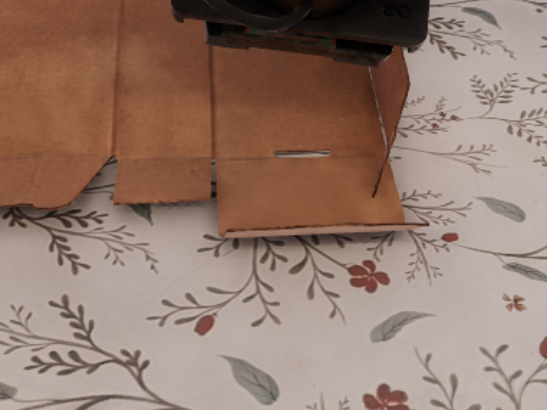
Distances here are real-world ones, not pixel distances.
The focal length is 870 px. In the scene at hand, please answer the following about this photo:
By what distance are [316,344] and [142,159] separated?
13.2cm

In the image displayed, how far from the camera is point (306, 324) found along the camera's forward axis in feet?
1.29

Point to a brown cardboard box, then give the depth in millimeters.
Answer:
[85,75], 480 millimeters

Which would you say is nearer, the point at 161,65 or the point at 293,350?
the point at 293,350

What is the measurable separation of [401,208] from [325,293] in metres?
0.06

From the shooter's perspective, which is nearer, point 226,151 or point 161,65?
point 226,151

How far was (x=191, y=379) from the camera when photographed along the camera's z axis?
376 millimetres

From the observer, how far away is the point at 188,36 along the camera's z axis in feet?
1.65

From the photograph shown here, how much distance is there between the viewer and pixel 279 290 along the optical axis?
404 mm

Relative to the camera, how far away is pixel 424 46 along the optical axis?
509mm

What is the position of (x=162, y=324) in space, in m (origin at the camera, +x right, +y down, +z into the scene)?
(-0.048, 0.052, 0.392)

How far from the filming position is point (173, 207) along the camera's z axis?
43.1cm

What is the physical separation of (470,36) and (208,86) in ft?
0.54

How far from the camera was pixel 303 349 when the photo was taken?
38.6cm

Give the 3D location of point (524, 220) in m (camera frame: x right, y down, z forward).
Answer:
(0.127, 0.008, 0.432)

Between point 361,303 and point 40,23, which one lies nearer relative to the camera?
point 361,303

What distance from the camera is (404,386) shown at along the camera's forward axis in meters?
0.38

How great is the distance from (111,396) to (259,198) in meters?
0.12
